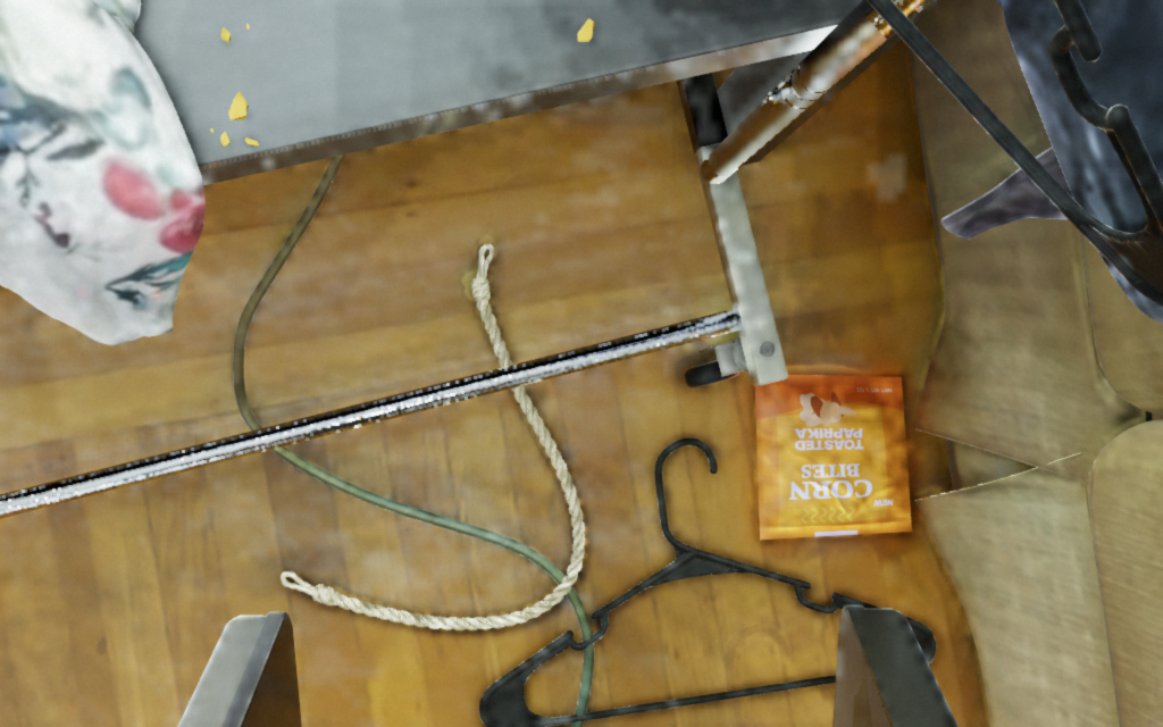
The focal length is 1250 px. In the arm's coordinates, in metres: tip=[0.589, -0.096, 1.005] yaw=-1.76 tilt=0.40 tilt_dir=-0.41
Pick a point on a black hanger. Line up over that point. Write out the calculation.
Black hanger: pixel (1146, 261)
Going straight down, the gripper lands at: (481, 442)
Gap right in the picture ≈ 0.251 m
Gap up in the picture ≈ 0.086 m
Picture right, in the arm's axes = (cos(yaw), sin(yaw)) = (cos(-1.76), sin(-1.76)) = (-0.188, -0.982)
Picture up, in the arm's axes = (-sin(yaw), cos(yaw)) = (0.982, -0.188)
Move = gap right × picture right + gap up × picture up = 0.251 × (-0.188, -0.982) + 0.086 × (0.982, -0.188) = (0.037, -0.263) m
Target = tip + move = (0.589, -0.096) + (0.037, -0.263) = (0.626, -0.359) m
Length of the move = √(0.037² + (-0.263)²) = 0.266 m
Lined up before the move (within 0.02 m)? 0.266 ≥ 0.02, so no
